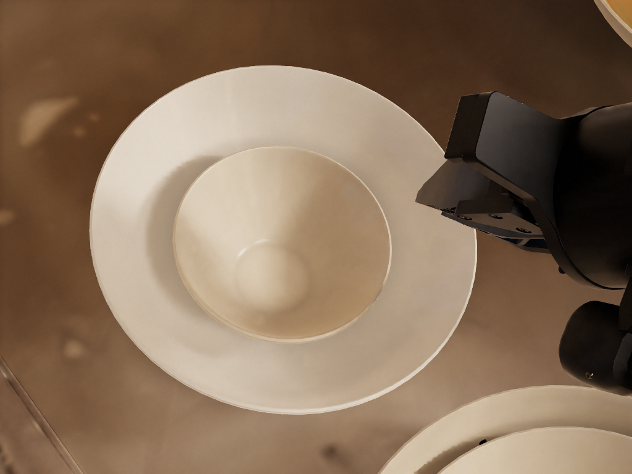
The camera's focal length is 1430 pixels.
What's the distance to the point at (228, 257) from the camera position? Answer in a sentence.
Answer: It's about 26.8 in away.
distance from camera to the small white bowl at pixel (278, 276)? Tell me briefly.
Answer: 27.0 in, roughly.
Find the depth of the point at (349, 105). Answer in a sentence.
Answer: That's 26.9 in.
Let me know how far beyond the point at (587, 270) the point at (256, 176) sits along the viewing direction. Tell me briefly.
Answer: About 6.6 in further away.
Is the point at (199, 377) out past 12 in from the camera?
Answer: yes
